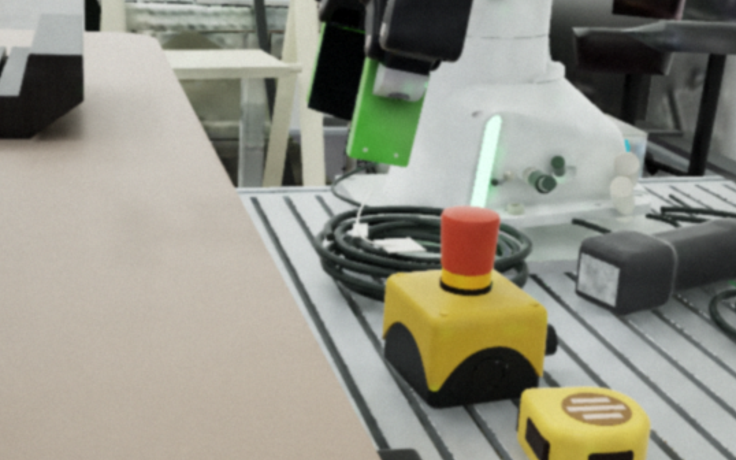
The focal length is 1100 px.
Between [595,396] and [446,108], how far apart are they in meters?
0.347

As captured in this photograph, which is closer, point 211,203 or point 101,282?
point 101,282

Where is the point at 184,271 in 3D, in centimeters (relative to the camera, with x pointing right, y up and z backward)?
(-7.2, -1.6, -43.3)

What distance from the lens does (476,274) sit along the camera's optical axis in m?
0.629

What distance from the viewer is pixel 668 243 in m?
0.783

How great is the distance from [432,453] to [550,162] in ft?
1.199

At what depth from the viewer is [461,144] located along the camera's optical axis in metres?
0.858

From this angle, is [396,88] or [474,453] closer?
[396,88]

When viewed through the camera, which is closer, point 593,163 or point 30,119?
point 30,119

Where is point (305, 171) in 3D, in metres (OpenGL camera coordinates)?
(-0.120, 0.112, -2.112)

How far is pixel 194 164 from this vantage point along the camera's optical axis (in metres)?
0.591

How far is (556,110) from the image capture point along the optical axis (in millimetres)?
870

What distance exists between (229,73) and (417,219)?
1.221 m

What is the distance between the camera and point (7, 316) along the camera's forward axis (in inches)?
14.91

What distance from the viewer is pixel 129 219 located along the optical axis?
1.615 ft

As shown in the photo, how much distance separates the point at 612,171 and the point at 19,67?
47.4cm

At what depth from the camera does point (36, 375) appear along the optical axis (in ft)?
1.105
